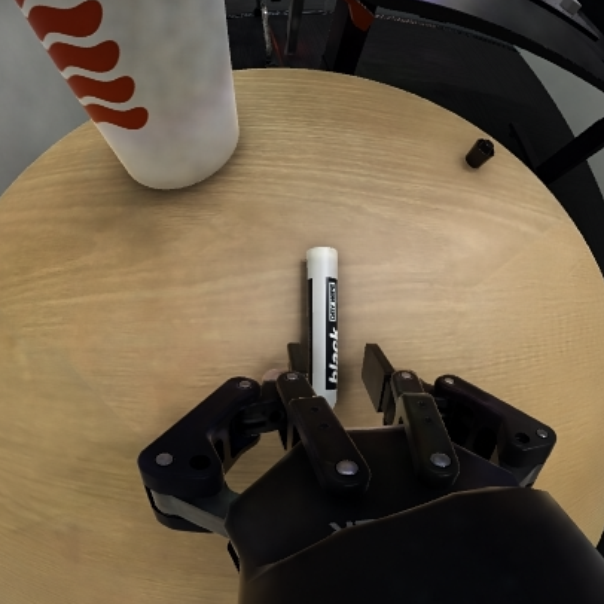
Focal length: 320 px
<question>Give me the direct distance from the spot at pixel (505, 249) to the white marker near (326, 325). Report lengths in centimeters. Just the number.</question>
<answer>17</answer>
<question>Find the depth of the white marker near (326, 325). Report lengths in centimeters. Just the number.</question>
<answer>18</answer>
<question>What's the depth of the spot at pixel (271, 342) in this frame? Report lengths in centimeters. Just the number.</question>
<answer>19</answer>
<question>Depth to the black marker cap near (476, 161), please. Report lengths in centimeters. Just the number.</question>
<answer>22</answer>
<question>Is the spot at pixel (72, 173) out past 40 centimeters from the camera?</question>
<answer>no</answer>
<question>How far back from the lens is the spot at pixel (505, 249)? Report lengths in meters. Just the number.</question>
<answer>0.22</answer>
